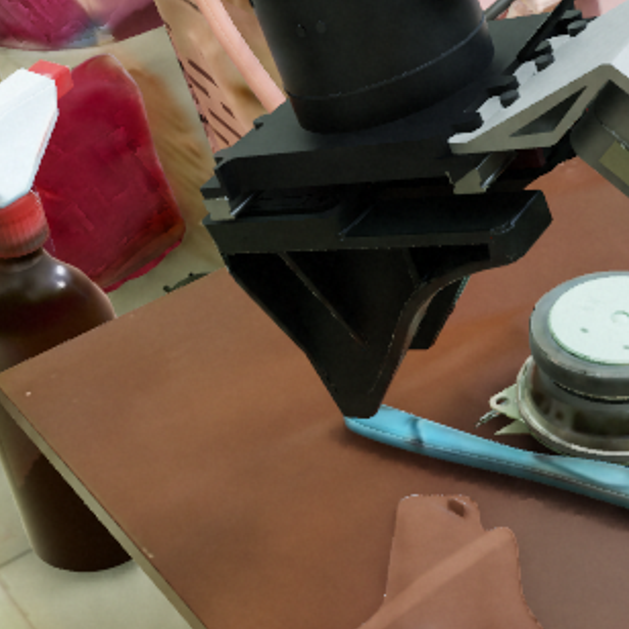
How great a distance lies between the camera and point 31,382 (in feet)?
1.951

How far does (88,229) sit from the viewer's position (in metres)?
0.985

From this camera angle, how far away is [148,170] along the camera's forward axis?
1021mm

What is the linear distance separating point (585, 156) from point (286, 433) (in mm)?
237

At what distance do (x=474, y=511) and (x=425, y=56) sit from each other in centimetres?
19.0

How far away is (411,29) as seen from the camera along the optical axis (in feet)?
1.194

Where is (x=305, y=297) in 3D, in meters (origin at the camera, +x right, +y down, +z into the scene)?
(-0.003, -0.005, 0.431)

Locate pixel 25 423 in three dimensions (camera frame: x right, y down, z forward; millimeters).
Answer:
(-117, 44, 582)

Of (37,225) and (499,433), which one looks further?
(37,225)

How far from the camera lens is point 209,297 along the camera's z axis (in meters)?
0.627

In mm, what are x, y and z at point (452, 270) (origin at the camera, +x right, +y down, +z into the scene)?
(35, -11, 368)

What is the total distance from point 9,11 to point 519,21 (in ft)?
3.214

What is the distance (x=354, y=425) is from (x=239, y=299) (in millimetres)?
109

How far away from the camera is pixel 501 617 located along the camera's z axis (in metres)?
0.457

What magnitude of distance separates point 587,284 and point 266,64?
1.072ft

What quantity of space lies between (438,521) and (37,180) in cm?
58.3

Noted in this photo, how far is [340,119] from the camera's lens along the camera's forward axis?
1.238 feet

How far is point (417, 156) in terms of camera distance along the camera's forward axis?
358 millimetres

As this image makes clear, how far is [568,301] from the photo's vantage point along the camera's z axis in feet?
1.716
